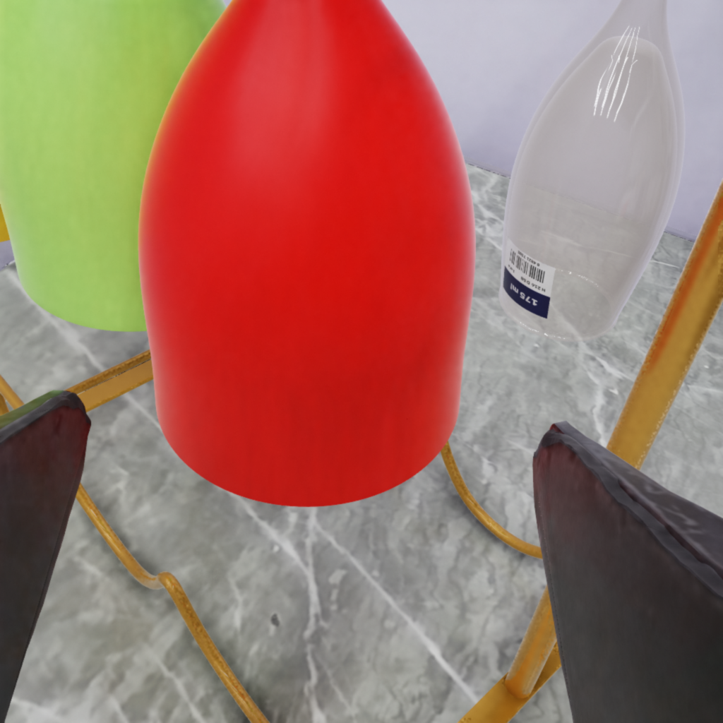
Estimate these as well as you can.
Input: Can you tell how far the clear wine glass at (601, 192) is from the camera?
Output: around 0.256 m
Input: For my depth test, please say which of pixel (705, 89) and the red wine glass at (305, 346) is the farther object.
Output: pixel (705, 89)
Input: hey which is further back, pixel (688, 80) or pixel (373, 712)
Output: pixel (688, 80)
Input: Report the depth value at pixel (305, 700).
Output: around 0.329 m
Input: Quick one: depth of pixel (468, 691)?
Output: around 0.336 m
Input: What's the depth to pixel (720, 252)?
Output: around 0.157 m
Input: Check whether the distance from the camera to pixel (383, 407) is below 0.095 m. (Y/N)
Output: N
